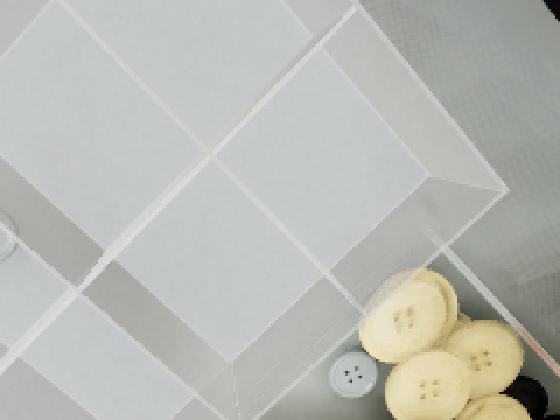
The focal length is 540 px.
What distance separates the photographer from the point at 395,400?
18.0 centimetres

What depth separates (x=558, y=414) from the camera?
19.9 cm

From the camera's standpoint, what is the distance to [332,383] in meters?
0.183

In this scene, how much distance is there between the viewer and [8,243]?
159 millimetres

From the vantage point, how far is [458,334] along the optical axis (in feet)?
0.601

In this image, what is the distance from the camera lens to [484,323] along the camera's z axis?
0.604 ft

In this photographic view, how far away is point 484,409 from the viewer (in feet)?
0.610
